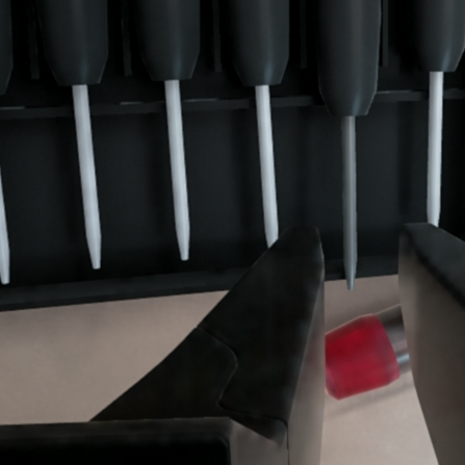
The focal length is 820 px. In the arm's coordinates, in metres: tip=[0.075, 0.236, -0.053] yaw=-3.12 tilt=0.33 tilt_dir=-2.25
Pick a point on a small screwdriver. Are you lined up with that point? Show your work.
Small screwdriver: pixel (244, 7)
Where the gripper would land: (303, 217)
Error right in the image ≈ -0.011 m
Error up in the image ≈ 0.035 m
Image right, in the arm's axes = (cos(yaw), sin(yaw)) = (cos(-3.12), sin(-3.12)) = (-1.000, -0.022)
Image up, in the arm's axes = (-sin(yaw), cos(yaw)) = (0.022, -1.000)
Move = error right * image right + error up * image up = -0.011 * (-1.000, -0.022) + 0.035 * (0.022, -1.000) = (0.012, -0.035) m
Goal = tip + move = (0.075, 0.236) + (0.012, -0.035) = (0.087, 0.201) m
Length of the move = sqrt(0.012^2 + (-0.035)^2) = 0.037 m
Lined up (within 0.02 m)? 0.037 >= 0.02, so no
